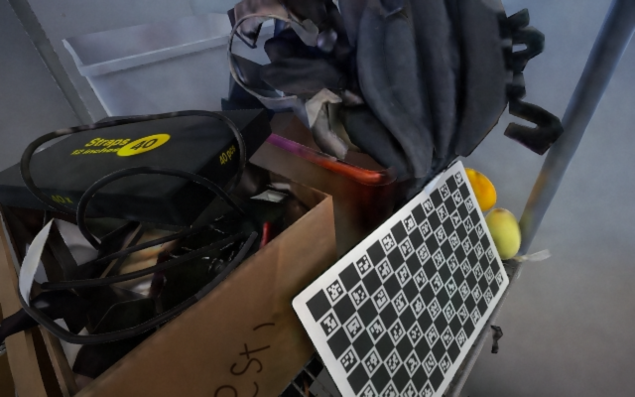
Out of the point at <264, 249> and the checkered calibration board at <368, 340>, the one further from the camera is the checkered calibration board at <368, 340>.
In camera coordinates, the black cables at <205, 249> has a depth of two hundred twenty-nine millimetres.
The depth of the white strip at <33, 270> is one hundred eighty millimetres.
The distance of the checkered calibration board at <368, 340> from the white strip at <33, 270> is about two hundred fifty-nine millimetres.
